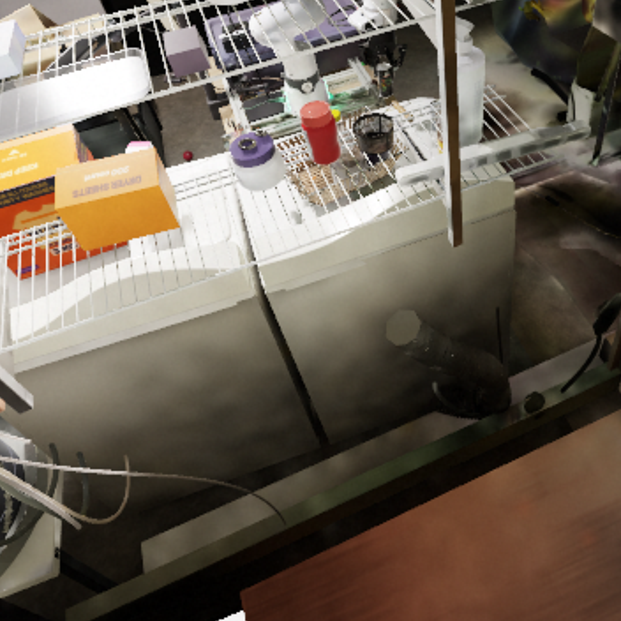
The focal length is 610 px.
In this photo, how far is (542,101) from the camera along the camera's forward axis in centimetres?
311.0

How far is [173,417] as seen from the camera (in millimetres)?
1858

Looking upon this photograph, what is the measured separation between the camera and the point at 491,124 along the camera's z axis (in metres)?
3.080

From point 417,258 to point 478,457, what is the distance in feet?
2.829

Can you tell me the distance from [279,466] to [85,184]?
1.358 meters

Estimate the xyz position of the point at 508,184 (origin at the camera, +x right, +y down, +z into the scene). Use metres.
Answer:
(0.503, -0.320, 1.440)

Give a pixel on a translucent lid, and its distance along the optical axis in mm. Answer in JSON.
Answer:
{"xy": [0, 120], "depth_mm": 850}

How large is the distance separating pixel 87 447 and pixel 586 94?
8.394 feet

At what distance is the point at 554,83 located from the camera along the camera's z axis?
10.225ft

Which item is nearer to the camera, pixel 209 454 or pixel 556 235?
pixel 209 454

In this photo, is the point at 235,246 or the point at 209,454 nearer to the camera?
the point at 235,246

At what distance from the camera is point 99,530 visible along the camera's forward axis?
7.424 ft

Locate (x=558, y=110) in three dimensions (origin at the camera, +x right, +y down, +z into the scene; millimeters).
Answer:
(1363, -1099, 3039)

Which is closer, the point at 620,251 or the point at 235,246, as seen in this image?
the point at 235,246

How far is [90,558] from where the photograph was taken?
7.264 ft

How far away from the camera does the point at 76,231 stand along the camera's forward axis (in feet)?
3.900

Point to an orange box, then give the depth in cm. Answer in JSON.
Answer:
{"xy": [108, 186], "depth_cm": 114.5}

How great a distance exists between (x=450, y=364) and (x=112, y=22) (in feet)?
4.706

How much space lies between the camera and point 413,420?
2.172 m
